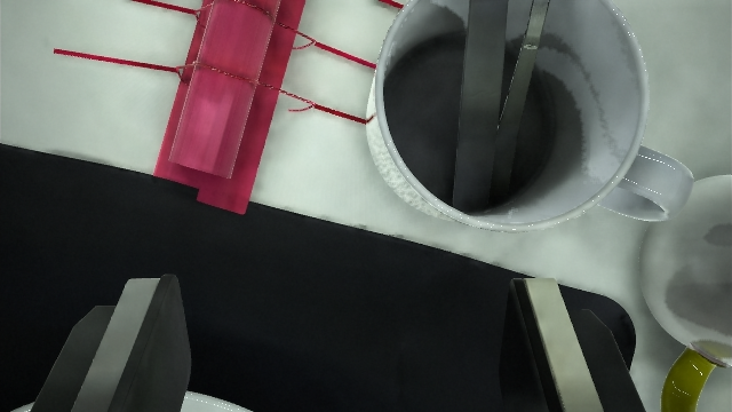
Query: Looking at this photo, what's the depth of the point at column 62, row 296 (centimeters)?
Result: 34.1 cm.
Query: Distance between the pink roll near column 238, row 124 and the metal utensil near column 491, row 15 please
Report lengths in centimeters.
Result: 12.1 cm.
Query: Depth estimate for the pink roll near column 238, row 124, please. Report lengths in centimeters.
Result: 32.2 cm.
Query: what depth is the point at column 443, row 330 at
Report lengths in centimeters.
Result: 34.3 cm.
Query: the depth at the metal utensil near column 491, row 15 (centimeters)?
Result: 25.4 cm.
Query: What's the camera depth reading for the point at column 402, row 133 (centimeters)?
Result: 33.6 cm.
